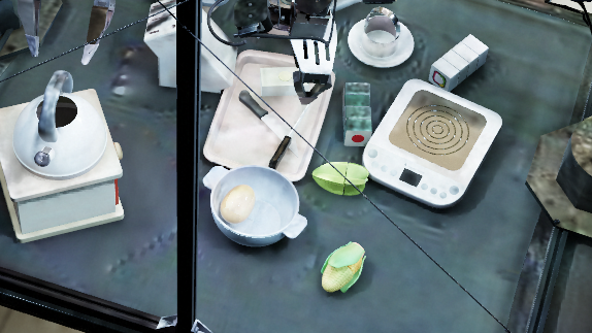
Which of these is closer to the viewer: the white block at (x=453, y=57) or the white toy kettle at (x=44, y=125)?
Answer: white toy kettle
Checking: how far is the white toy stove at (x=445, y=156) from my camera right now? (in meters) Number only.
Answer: 2.10
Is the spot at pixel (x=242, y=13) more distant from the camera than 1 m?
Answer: Yes
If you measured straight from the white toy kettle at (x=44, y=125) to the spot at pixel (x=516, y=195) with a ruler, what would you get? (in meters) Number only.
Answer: 0.68
